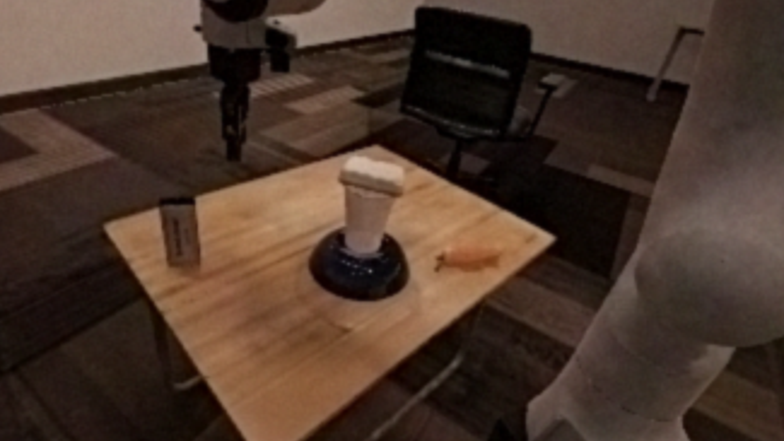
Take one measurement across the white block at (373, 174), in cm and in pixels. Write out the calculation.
Physical span ≈ 10.7 cm
Edges: (343, 167), (405, 183)
Span in pixels = sqrt((405 - 343)^2 + (183 - 167)^2) = 64 px
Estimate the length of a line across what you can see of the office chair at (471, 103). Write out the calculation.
Physical span ≈ 55.6 cm
Edges: (403, 89), (540, 118)
Span in pixels = sqrt((540 - 403)^2 + (118 - 89)^2) = 140 px
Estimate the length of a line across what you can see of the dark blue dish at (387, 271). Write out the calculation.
Physical span ≈ 18.9 cm
Edges: (309, 259), (409, 271)
Span in pixels = sqrt((409 - 309)^2 + (271 - 259)^2) = 101 px
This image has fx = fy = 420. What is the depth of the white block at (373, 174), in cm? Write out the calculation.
Distance = focal length * physical span / span in pixels = 420 * 10.7 / 64 = 70.2 cm
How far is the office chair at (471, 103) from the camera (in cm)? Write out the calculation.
Distance = focal length * physical span / span in pixels = 420 * 55.6 / 140 = 166.8 cm
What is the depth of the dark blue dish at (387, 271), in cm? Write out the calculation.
Distance = focal length * physical span / span in pixels = 420 * 18.9 / 101 = 78.6 cm
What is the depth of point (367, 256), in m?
0.771
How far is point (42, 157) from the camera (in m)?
2.082
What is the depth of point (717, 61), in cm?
31.7
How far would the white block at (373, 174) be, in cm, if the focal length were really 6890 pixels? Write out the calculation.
Distance = focal length * physical span / span in pixels = 6890 * 10.7 / 64 = 1151.9 cm
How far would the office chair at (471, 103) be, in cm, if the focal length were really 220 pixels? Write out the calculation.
Distance = focal length * physical span / span in pixels = 220 * 55.6 / 140 = 87.4 cm
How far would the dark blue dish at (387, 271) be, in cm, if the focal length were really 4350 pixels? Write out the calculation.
Distance = focal length * physical span / span in pixels = 4350 * 18.9 / 101 = 814.0 cm
